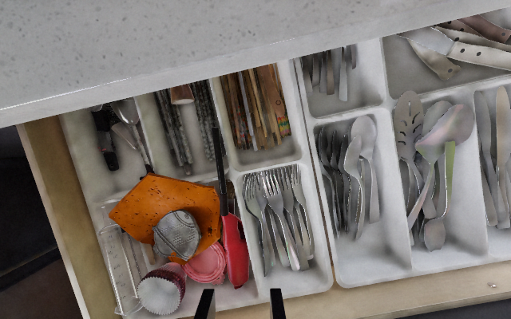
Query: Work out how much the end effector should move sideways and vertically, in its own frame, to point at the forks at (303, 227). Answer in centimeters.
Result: 9.2 centimeters right / 4.9 centimeters down
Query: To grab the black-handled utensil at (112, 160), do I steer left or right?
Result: left
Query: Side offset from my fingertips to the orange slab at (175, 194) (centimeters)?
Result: 11.4 centimeters left
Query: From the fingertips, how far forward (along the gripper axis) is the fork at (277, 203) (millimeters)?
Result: 180 millimeters
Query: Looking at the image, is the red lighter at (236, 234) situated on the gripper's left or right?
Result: left
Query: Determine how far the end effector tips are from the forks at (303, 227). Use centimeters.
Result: 21.3 centimeters
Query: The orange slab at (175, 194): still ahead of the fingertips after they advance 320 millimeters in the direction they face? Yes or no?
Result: no
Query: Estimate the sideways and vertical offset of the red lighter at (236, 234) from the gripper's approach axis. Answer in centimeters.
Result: 2.3 centimeters left / 5.2 centimeters down
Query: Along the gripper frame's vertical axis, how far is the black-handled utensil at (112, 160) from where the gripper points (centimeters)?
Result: 6.8 centimeters up
